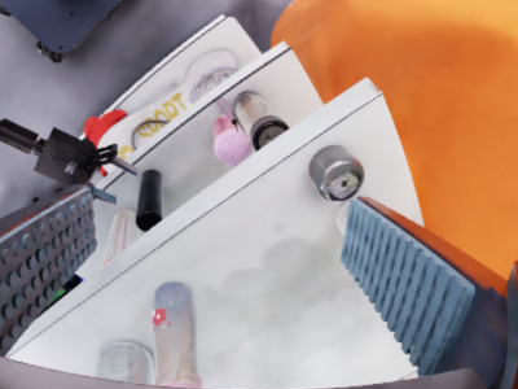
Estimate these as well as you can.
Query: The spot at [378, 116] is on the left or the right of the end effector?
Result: Right.
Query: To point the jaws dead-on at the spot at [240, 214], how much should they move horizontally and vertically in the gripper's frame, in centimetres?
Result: Right 2.1 cm / down 9.0 cm.
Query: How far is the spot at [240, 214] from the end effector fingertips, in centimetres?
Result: 30.6 cm.
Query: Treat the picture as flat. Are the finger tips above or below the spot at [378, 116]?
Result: Below.
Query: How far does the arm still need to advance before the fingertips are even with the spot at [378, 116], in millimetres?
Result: 269 mm.
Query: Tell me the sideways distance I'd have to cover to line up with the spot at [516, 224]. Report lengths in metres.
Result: Right 0.390 m.
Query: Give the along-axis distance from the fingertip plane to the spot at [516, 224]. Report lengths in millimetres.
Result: 177 mm.
